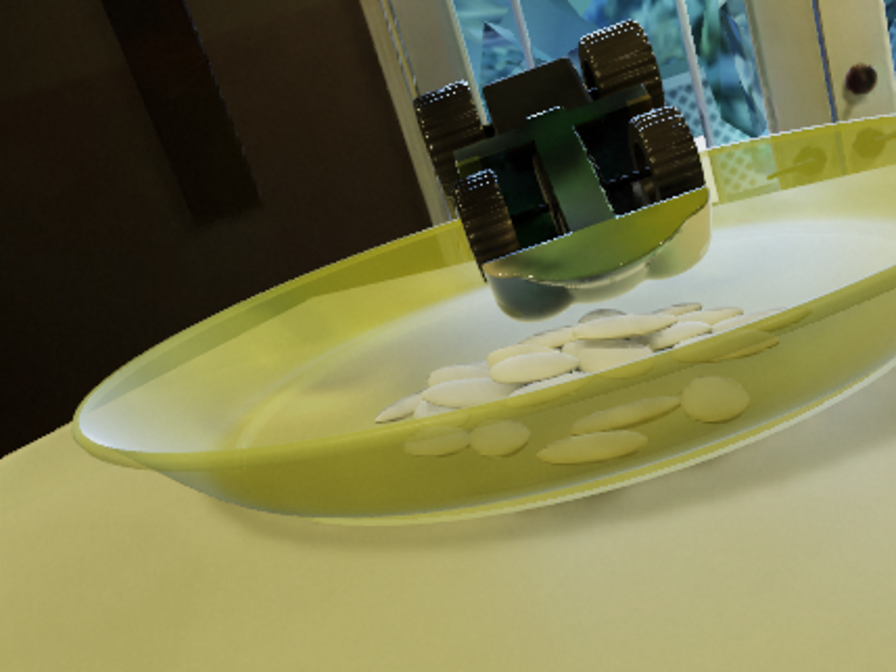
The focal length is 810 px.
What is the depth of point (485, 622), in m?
0.085
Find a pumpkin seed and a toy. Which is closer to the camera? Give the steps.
Pumpkin seed: at (602, 328), depth ≈ 13.9 cm
Toy: at (567, 165), depth ≈ 17.9 cm
Compare the depths: 13.9 < 17.9
Closer: pumpkin seed
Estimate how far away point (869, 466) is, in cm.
9.2
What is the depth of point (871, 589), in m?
0.072
